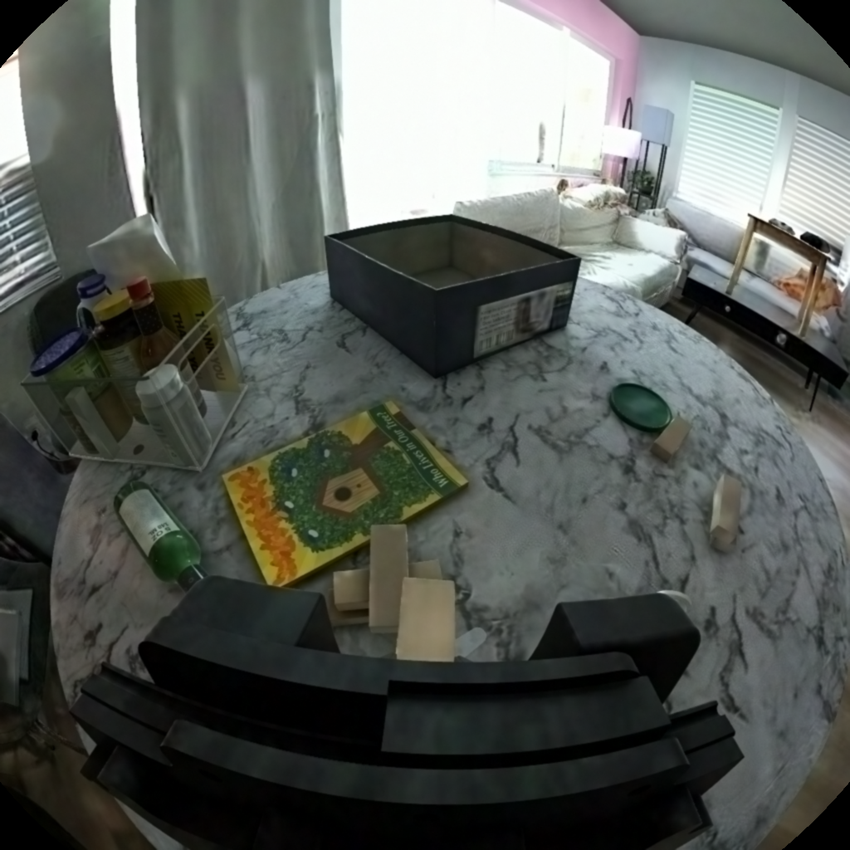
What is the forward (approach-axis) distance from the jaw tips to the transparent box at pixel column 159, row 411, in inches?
6.5 in
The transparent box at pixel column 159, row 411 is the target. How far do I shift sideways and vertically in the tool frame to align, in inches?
left 9.4 in / up 2.7 in
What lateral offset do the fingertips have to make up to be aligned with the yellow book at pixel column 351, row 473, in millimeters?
left 71 mm
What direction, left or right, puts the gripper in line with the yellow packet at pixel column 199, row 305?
left
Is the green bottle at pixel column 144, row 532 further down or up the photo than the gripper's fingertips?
up
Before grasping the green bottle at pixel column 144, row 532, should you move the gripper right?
no
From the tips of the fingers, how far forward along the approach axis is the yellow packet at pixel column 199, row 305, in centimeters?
25.9 cm
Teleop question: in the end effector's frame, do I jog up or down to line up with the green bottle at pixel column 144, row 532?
down
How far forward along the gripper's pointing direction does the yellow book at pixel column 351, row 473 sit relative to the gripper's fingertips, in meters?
0.211 m
